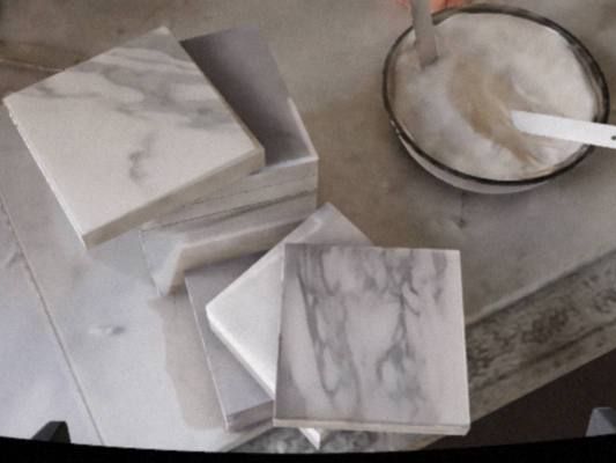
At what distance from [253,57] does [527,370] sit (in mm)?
256

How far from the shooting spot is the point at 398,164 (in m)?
0.581

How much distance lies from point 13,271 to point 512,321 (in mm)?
326

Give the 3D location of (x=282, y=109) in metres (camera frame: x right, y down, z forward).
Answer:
(-0.014, -0.068, 0.462)

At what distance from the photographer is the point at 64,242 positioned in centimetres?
54.6

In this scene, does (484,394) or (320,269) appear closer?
(320,269)

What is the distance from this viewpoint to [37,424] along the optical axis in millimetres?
488

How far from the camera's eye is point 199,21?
0.645 m

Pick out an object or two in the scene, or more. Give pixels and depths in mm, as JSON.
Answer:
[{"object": "silver blade", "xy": [564, 130], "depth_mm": 553}, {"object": "veined marble tile", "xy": [368, 325], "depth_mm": 442}]

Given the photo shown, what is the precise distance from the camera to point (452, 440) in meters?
1.315

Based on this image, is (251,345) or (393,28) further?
(393,28)

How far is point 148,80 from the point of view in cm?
45.2

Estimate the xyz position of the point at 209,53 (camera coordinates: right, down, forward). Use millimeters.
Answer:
(-57, -103, 481)

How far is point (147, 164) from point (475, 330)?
240 millimetres

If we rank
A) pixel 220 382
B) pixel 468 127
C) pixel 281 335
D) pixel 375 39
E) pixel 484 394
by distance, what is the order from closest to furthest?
pixel 281 335 < pixel 220 382 < pixel 484 394 < pixel 468 127 < pixel 375 39

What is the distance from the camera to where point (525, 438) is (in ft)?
4.327

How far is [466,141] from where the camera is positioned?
54.3 cm

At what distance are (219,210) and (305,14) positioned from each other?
252 mm
